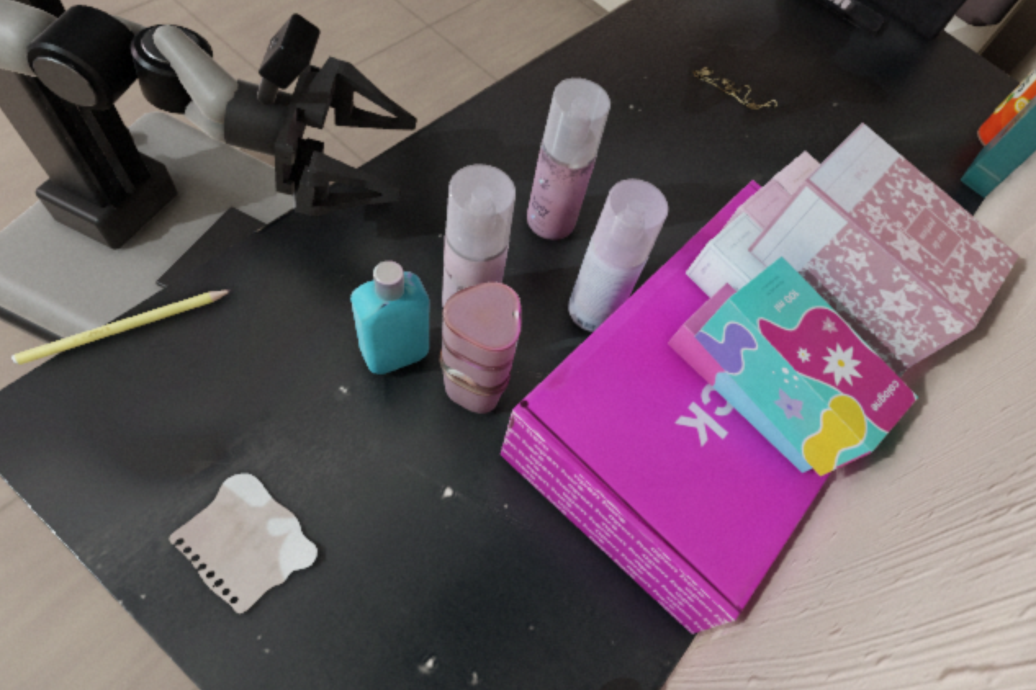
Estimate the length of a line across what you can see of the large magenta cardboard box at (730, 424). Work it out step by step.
True size ≈ 21.7 cm
Edges: (618, 308), (809, 506)
Size in the image = √((809 − 618)² + (506 − 308)²) = 275 px
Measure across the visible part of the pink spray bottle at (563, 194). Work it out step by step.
True size ≈ 4.9 cm
Edges: (533, 186), (582, 199)
Size in the image = √((582 − 533)² + (199 − 186)²) = 51 px
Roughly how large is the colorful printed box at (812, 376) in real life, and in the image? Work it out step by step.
True size ≈ 13.8 cm
Edges: (733, 294), (877, 444)
Size in the image = √((877 − 733)² + (444 − 294)²) = 208 px
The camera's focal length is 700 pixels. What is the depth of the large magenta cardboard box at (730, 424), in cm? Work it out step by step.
Depth = focal length × true size / size in the image = 700 × 21.7 / 275 = 55.2 cm
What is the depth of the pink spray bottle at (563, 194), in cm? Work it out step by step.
Depth = focal length × true size / size in the image = 700 × 4.9 / 51 = 67.3 cm
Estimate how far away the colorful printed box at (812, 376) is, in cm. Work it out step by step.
Depth = focal length × true size / size in the image = 700 × 13.8 / 208 = 46.4 cm
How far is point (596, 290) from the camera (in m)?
0.621
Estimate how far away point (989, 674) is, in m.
0.227
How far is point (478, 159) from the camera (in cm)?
75.7
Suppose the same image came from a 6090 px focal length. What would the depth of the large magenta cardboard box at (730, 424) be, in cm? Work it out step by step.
Depth = focal length × true size / size in the image = 6090 × 21.7 / 275 = 480.6 cm
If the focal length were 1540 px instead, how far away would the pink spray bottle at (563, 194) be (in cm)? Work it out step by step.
Depth = focal length × true size / size in the image = 1540 × 4.9 / 51 = 148.0 cm
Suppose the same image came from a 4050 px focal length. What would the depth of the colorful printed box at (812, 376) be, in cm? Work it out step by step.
Depth = focal length × true size / size in the image = 4050 × 13.8 / 208 = 268.7 cm
